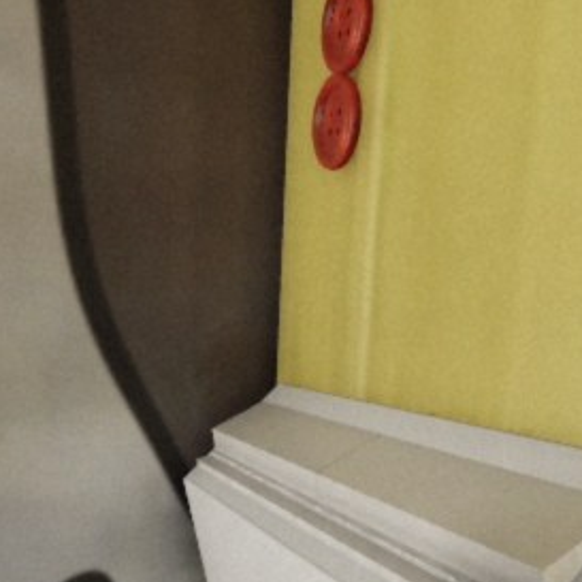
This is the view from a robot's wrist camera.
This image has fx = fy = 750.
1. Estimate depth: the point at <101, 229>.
Approx. 270 mm.
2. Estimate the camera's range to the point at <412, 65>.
Approx. 219 mm.
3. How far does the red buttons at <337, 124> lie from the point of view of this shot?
Approx. 252 mm.
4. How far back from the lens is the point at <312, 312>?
Approx. 275 mm.
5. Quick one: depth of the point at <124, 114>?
Approx. 270 mm.
